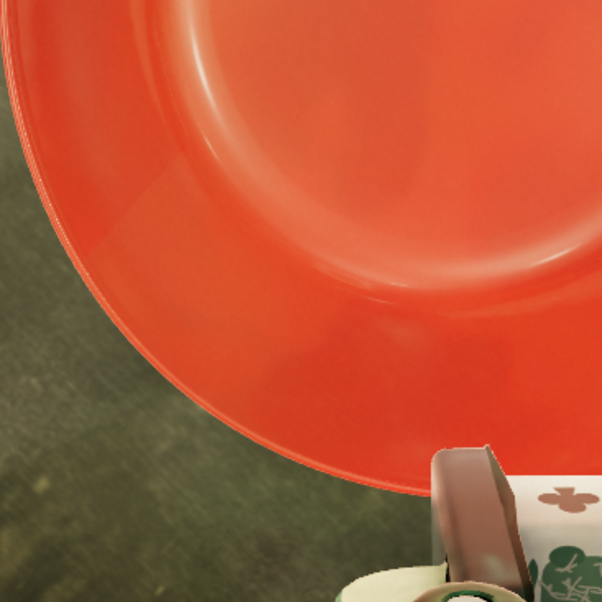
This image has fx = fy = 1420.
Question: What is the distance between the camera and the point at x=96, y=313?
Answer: It's about 229 millimeters away.

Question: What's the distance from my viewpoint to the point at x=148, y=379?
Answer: 232 millimeters, roughly.

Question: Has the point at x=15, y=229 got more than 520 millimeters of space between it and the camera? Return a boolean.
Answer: false

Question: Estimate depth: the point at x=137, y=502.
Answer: Estimated at 238 millimeters.

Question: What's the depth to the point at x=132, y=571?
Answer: Roughly 242 millimeters from the viewpoint.

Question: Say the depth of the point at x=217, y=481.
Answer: About 237 millimeters.

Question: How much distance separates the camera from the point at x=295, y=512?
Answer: Depth: 239 millimeters.

